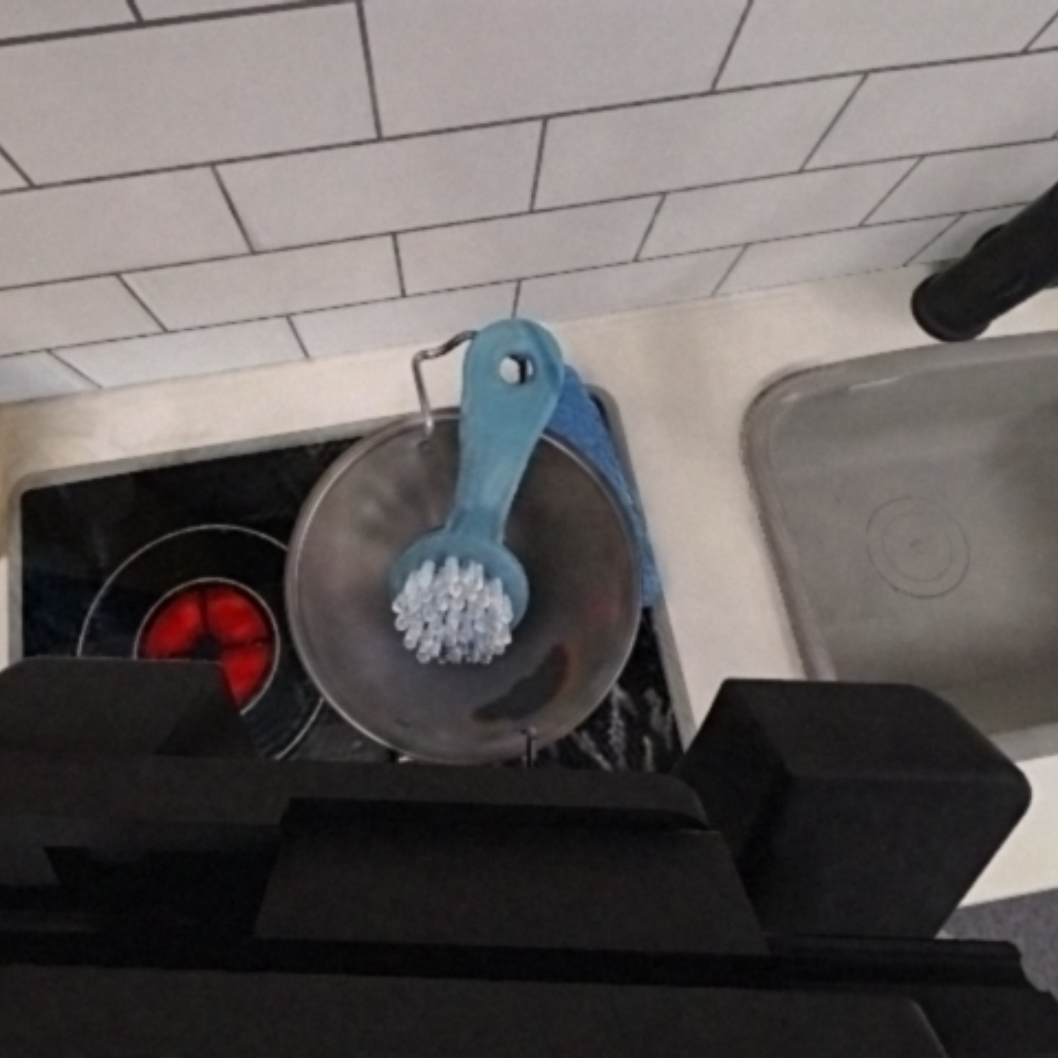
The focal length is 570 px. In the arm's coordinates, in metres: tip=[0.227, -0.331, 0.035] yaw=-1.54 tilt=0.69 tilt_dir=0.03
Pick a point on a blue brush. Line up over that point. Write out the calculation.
Blue brush: pixel (486, 587)
Going straight down, the gripper lands at: (457, 727)
Offset right in the picture ≈ 0.006 m
Offset up in the picture ≈ 0.048 m
Picture right, in the arm's axes = (cos(yaw), sin(yaw)) = (cos(-1.54), sin(-1.54)) = (0.031, -1.000)
Picture up, in the arm's axes = (-sin(yaw), cos(yaw)) = (1.000, 0.031)
Move = offset right · picture right + offset up · picture up = 0.006 · (0.031, -1.000) + 0.048 · (1.000, 0.031) = (0.048, -0.005) m
Target = tip + move = (0.227, -0.331) + (0.048, -0.005) = (0.275, -0.336) m
Distance to move = √(0.048² + (-0.005)²) = 0.048 m
Lined up to begin with (within 0.02 m)? 0.048 ≥ 0.02, so no
